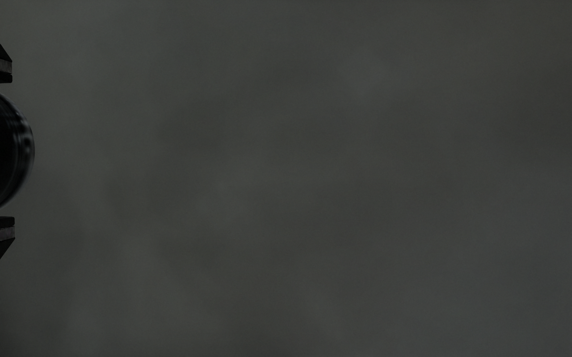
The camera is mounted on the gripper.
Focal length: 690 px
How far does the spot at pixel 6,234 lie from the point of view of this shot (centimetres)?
15.7 centimetres
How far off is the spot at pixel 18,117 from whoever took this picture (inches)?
6.3 inches
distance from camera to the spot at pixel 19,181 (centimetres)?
16.0 centimetres
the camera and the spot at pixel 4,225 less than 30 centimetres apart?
yep
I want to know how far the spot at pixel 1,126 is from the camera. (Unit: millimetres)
152 millimetres
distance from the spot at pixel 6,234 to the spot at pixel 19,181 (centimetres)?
1.3 centimetres
